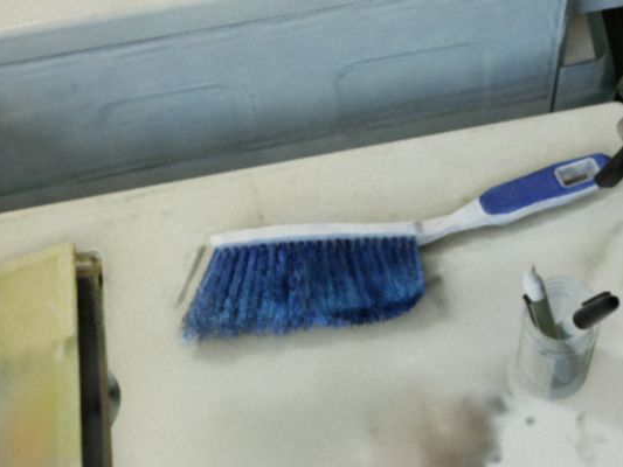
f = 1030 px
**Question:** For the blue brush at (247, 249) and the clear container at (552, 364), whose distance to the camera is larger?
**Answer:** blue brush

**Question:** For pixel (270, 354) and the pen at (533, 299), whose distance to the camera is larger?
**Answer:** pixel (270, 354)

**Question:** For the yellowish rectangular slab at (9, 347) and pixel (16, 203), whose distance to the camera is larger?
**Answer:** pixel (16, 203)

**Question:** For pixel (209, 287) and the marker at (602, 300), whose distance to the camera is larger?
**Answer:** pixel (209, 287)

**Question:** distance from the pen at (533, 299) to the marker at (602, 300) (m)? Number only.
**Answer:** 0.038

